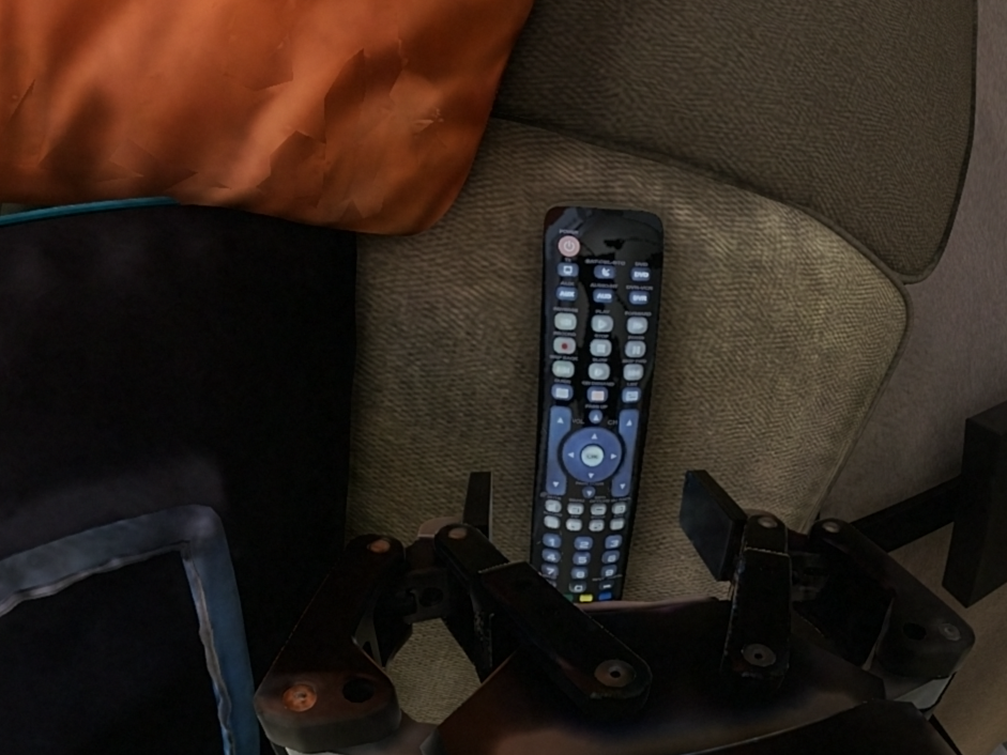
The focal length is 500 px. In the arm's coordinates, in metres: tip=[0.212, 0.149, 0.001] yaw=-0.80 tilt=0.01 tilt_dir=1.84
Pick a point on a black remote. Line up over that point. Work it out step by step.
Black remote: at (618, 339)
Going straight down, the gripper lands at: (573, 449)
Gap right in the picture ~ 0.016 m
Gap up in the picture ~ 0.048 m
Picture right, in the arm's axes = (cos(yaw), sin(yaw)) = (cos(-0.80), sin(-0.80)) = (0.697, -0.717)
Picture up, in the arm's axes = (-sin(yaw), cos(yaw)) = (0.717, 0.697)
Move = gap right * picture right + gap up * picture up = 0.016 * (0.697, -0.717) + 0.048 * (0.717, 0.697) = (0.046, 0.022) m
Goal = tip + move = (0.212, 0.149) + (0.046, 0.022) = (0.258, 0.171) m
Length of the move = sqrt(0.046**2 + 0.022**2) = 0.051 m
Lined up before the move (within 0.02 m)? 0.051 >= 0.02, so no
